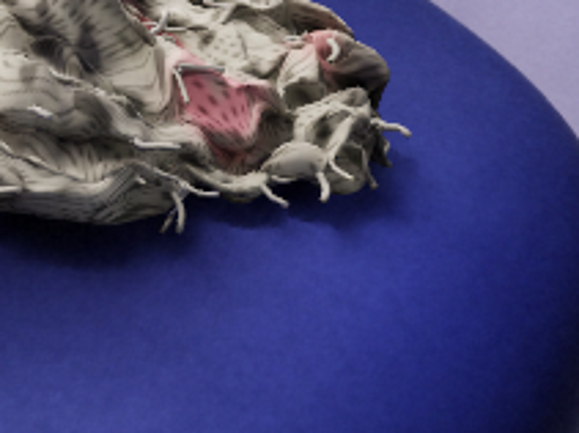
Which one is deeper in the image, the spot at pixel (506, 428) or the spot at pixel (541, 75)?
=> Looks like the spot at pixel (541, 75).
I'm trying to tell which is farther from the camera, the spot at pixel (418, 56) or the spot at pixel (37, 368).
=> It's the spot at pixel (418, 56).
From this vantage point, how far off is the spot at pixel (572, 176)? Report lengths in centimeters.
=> I'd estimate 33.3 cm.
